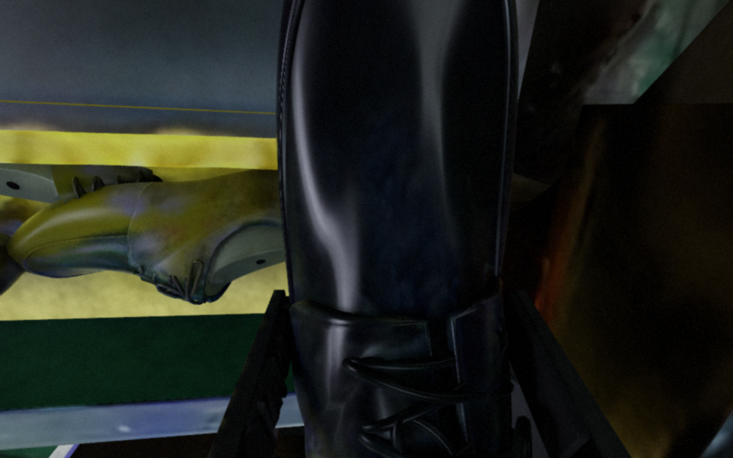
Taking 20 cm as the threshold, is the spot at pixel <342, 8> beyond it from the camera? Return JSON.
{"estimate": false}
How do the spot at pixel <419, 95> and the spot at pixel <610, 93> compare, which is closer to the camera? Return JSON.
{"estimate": "spot at pixel <419, 95>"}
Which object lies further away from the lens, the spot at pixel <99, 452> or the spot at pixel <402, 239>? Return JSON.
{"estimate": "spot at pixel <99, 452>"}
